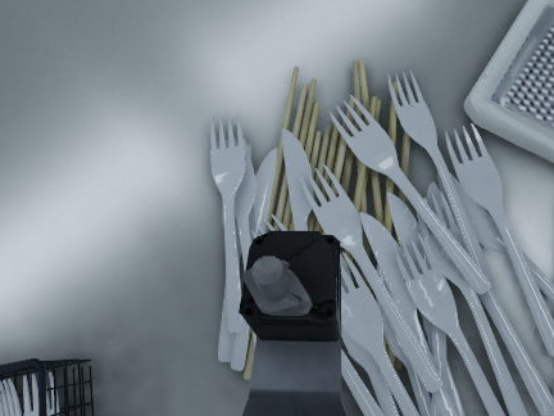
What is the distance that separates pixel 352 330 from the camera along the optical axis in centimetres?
24.8

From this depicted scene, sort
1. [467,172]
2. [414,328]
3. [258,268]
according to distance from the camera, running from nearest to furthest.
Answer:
[258,268], [414,328], [467,172]

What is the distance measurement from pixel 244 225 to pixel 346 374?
0.394ft

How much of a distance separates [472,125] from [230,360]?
239mm

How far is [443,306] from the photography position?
0.24 meters

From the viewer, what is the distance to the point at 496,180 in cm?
25.7

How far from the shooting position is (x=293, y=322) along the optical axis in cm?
10.2

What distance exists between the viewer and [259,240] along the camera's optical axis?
0.380 feet

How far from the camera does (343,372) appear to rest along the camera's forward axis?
245mm

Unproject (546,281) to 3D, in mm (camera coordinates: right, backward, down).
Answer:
(176, -240, 48)

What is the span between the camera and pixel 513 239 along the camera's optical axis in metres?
0.24

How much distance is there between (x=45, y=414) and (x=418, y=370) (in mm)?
224

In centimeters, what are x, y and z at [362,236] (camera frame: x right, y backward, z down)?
(5.8, -25.7, 1.9)

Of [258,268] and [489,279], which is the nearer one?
[258,268]

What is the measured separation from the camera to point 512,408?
231mm

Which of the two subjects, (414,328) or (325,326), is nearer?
(325,326)

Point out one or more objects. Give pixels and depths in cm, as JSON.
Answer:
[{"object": "white fork", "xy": [472, 175], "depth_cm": 26.2}]

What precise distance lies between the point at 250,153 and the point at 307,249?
20.3 cm
